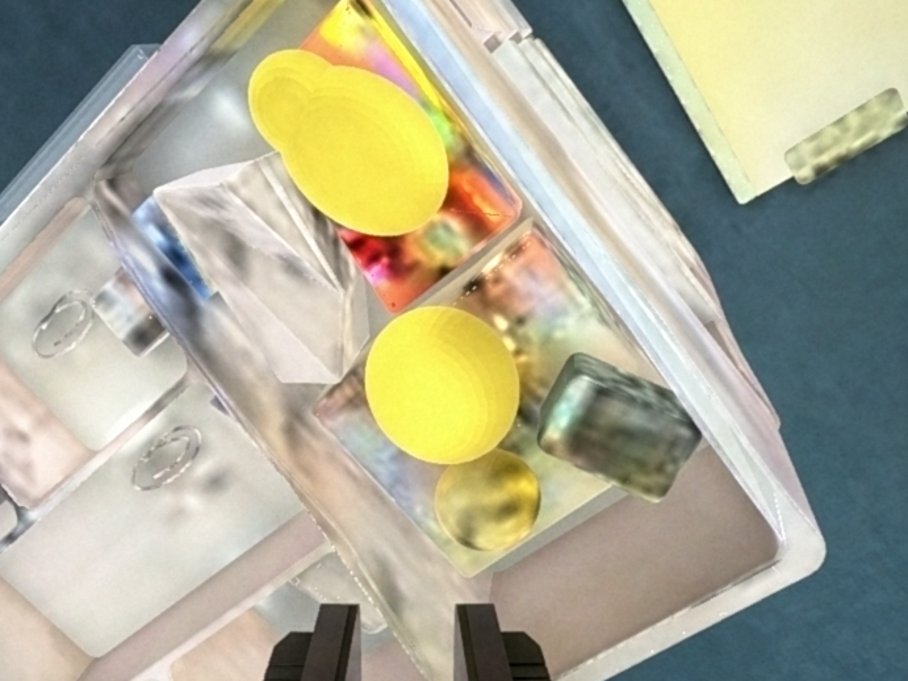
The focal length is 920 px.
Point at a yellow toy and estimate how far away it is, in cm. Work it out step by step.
Pixel: (375, 183)
Edge pixels: (268, 56), (430, 219)
Apparent size = sqrt((430 - 268)^2 + (219 - 56)^2) = 230 px
Real size: about 4.2 cm
Distance from the camera = focal length * real size / apparent size = 920 * 4.2 / 230 = 16.8 cm
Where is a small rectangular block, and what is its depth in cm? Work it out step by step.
Pixel: (593, 400)
Edge pixels: (549, 393), (688, 460)
Apparent size = sqrt((688 - 549)^2 + (460 - 393)^2) = 154 px
Real size: about 3.2 cm
Distance from the camera = focal length * real size / apparent size = 920 * 3.2 / 154 = 19.1 cm
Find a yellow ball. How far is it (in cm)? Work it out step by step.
Pixel: (444, 356)
Edge pixels: (442, 306), (442, 464)
Apparent size = 464 - 306 = 158 px
Real size: about 3.2 cm
Distance from the camera = focal length * real size / apparent size = 920 * 3.2 / 158 = 18.6 cm
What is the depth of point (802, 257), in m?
0.382
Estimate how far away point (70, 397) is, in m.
0.247
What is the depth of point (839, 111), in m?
0.353
